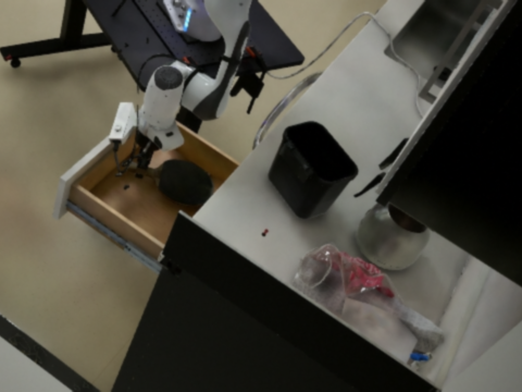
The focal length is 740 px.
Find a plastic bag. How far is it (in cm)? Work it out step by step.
Position in the image: (315, 262)
Edge pixels: (299, 261), (391, 281)
Span in the image = √((391 − 299)² + (281 − 261)²) = 94 px
True span ≈ 20.7 cm
Depth = focal length × true span ÷ span in the image = 740 × 20.7 ÷ 94 = 163.0 cm
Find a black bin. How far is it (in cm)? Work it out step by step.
Position in the image: (318, 181)
Edge pixels: (282, 138), (334, 200)
Span in the image = √((334 − 282)² + (200 − 138)²) = 81 px
True span ≈ 20.3 cm
Depth = focal length × true span ÷ span in the image = 740 × 20.3 ÷ 81 = 185.5 cm
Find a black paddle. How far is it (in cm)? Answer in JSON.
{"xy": [183, 183], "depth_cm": 201.6}
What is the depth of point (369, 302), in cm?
169.7
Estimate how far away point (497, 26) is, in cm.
101.7
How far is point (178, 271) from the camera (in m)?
1.705
